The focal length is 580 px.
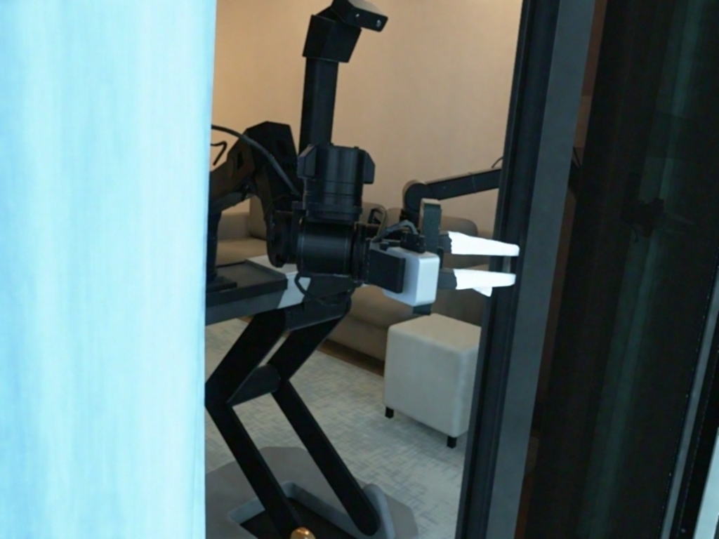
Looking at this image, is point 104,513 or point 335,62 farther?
point 335,62

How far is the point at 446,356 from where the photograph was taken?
2.324 m

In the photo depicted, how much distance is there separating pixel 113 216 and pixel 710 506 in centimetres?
187.4

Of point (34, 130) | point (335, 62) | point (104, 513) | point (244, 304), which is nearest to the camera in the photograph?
point (34, 130)

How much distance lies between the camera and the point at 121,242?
0.494m

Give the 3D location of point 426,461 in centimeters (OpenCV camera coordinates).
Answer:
(26.3, 75.2, 227.4)

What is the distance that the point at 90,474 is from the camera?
53.9 cm

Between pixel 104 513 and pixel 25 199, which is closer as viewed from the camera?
pixel 25 199

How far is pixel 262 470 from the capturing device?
1.387 m

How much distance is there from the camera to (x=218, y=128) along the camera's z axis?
0.620m

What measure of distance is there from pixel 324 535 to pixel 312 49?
1202 millimetres

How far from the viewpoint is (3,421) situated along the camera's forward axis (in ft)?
1.678

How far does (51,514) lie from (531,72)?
0.604 m

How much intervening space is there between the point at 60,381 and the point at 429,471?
74.52 inches

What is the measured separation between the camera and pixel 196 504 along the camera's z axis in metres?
0.643

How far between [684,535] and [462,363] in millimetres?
895

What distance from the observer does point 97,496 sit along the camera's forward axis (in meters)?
0.545

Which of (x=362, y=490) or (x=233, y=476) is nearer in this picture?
(x=362, y=490)

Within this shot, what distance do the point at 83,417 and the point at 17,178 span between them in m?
0.218

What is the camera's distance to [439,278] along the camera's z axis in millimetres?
560

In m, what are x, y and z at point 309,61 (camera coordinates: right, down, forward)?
(-0.106, -0.438, 1.222)

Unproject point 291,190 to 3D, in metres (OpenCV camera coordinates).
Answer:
(-0.075, -0.087, 0.640)

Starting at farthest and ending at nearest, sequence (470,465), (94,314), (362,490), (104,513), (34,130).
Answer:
(362,490), (470,465), (104,513), (94,314), (34,130)
